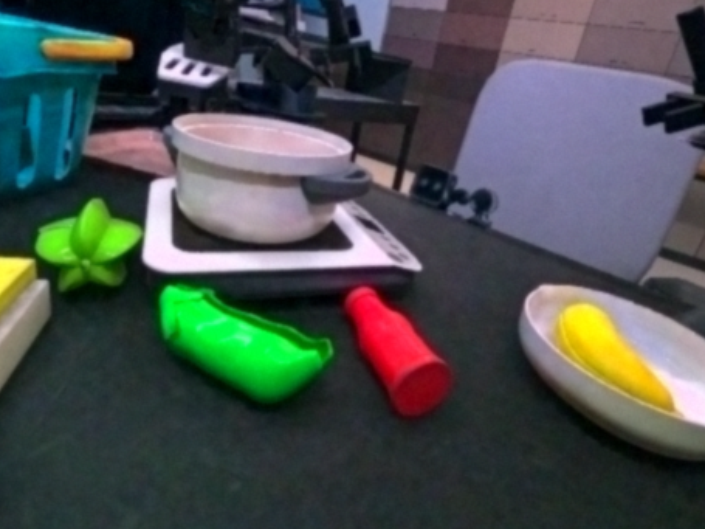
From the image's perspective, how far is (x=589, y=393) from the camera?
0.205 m

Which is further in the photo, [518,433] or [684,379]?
[684,379]

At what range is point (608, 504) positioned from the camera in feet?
0.608

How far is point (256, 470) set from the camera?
0.168 metres

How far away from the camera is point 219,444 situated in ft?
0.573

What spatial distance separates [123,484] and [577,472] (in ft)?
0.599

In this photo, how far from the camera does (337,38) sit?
0.601m

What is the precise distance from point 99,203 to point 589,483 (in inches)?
11.23

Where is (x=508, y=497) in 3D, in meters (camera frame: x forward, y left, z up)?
(0.179, -0.062, -0.088)

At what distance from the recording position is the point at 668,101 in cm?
46.9

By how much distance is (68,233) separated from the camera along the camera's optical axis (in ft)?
0.740

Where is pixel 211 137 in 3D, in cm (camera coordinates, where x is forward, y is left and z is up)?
(29.2, 10.4, 9.8)

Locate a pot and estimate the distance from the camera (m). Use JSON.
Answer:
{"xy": [231, 162], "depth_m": 0.216}

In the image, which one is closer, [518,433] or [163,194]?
[518,433]

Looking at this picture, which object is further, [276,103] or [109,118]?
[276,103]

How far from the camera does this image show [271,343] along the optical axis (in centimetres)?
18.8

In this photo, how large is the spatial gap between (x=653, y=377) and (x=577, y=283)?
0.180 meters

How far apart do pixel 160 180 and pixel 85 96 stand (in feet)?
0.326
